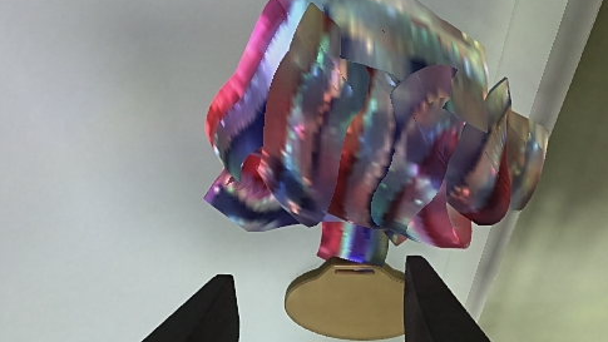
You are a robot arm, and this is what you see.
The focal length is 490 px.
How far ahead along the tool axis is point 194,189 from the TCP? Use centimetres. 2.2 cm forward.
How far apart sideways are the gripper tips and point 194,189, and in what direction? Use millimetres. It's 29 mm left.
